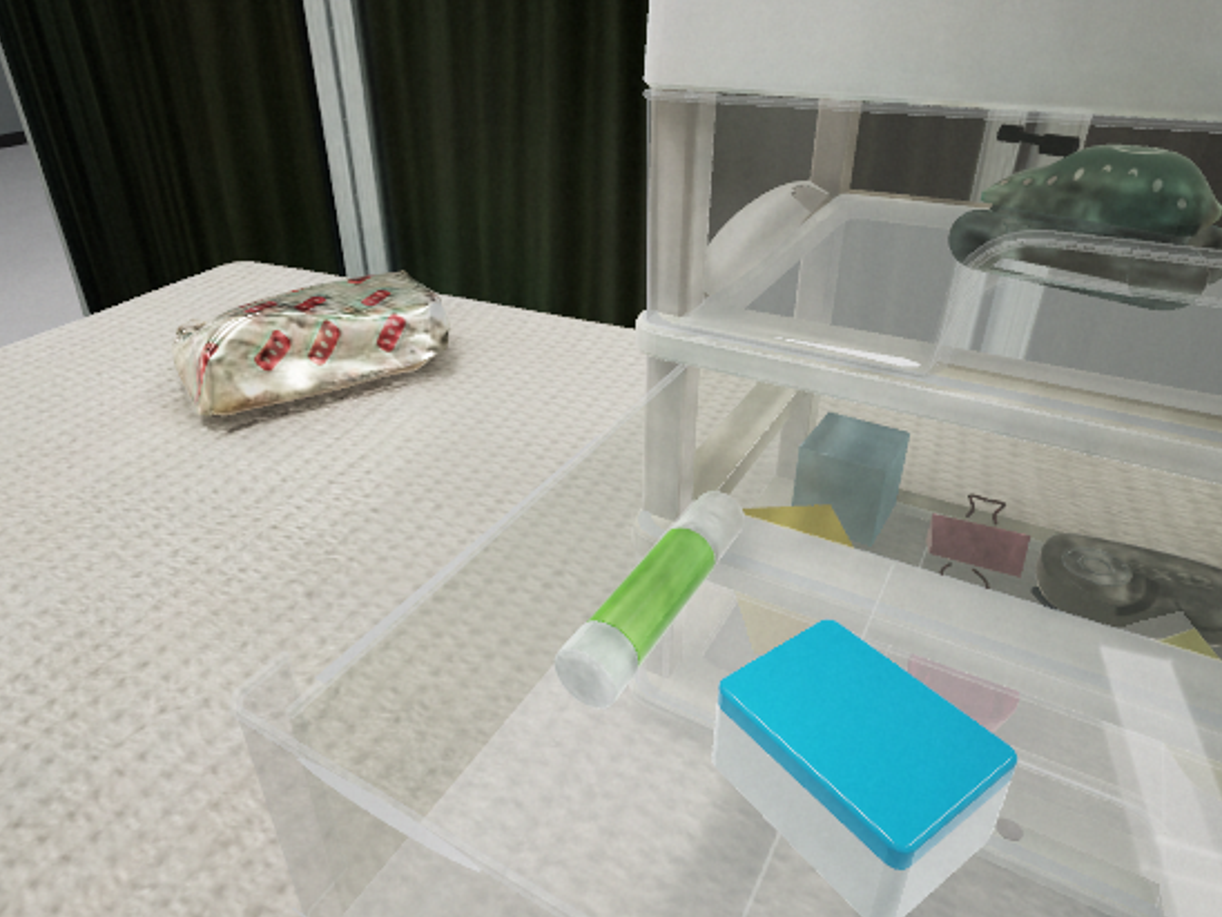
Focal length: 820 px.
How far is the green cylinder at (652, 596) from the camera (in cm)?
17.7
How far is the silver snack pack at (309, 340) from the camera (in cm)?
44.8
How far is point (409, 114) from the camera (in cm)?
66.7
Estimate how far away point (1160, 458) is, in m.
0.150
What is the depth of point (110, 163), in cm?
90.9
